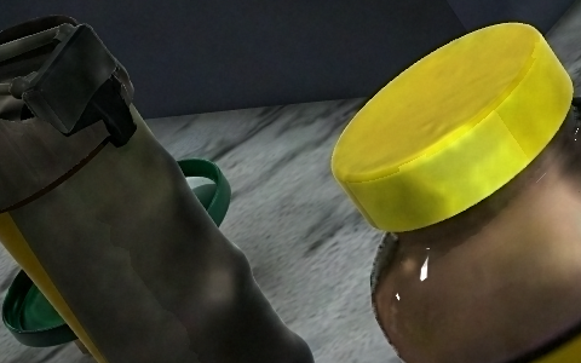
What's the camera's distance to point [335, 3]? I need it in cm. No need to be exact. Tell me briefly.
Maybe 111 cm.
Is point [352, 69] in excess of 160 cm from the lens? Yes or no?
No
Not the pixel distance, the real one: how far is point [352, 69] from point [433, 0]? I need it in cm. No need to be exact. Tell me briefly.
I get 7 cm.
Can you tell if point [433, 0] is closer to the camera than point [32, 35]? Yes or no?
No
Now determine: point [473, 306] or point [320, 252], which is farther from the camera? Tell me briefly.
Point [320, 252] is the more distant one.
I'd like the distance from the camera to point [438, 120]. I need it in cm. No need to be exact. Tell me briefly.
I'd estimate 67 cm.
